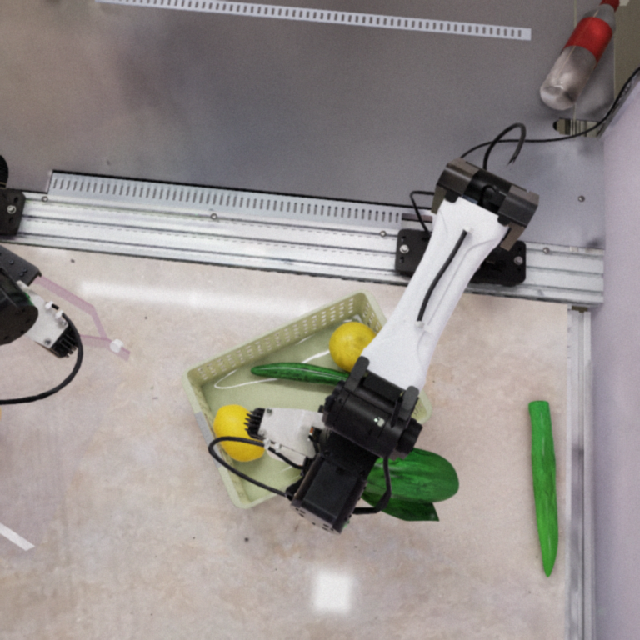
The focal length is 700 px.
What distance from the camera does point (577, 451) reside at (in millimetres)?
1064

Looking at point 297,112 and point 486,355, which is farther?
point 297,112

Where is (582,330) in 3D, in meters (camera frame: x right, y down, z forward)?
(0.424, 0.017, 1.130)

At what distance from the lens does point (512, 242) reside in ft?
2.241

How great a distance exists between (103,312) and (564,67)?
838 millimetres

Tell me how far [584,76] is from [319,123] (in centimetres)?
44.0

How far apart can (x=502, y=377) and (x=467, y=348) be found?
68mm

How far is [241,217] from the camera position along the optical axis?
1.127 meters

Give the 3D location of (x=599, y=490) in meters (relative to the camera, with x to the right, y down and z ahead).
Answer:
(0.414, 0.252, 1.033)

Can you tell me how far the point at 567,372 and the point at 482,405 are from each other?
14.8cm

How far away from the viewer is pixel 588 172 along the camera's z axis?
3.761 feet

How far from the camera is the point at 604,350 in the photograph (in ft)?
3.505

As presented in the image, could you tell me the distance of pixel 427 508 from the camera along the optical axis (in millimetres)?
858

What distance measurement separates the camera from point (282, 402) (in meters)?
1.026

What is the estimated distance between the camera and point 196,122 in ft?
3.864

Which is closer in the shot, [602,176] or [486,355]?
[486,355]

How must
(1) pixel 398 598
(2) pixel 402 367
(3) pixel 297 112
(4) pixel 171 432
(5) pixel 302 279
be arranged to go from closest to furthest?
(2) pixel 402 367
(1) pixel 398 598
(4) pixel 171 432
(5) pixel 302 279
(3) pixel 297 112
